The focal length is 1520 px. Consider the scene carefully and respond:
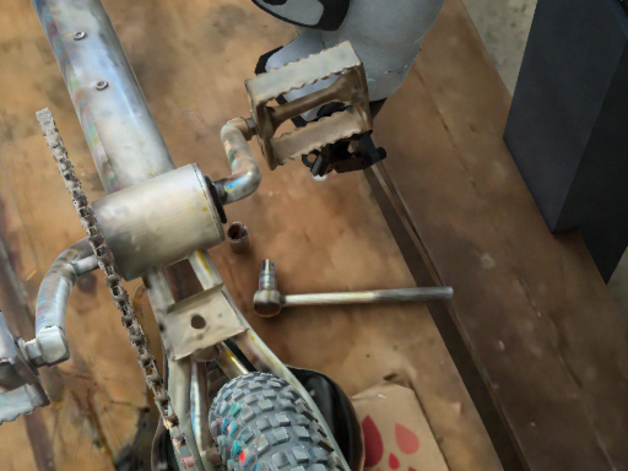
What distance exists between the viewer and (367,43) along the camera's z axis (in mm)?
1256

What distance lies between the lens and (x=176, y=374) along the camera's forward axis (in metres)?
0.960

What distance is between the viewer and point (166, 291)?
3.196ft

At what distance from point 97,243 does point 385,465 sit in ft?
1.921

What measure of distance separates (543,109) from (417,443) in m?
0.451

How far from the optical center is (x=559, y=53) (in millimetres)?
1550

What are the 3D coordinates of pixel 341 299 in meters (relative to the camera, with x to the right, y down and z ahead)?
(0.026, 0.062, 1.456)

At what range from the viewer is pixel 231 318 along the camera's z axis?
3.180 feet

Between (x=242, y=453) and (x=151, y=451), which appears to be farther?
(x=151, y=451)

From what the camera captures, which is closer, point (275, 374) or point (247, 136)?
point (275, 374)

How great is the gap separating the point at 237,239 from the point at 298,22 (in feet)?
0.923

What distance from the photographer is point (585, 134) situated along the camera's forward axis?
1.568 metres

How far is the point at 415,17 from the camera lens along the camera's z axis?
1.220m

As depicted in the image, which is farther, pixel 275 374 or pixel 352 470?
pixel 352 470

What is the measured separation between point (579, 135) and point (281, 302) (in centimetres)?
37.8

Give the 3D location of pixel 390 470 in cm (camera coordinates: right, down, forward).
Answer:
(7.1, 21.7, 140.4)

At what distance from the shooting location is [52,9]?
1138 millimetres
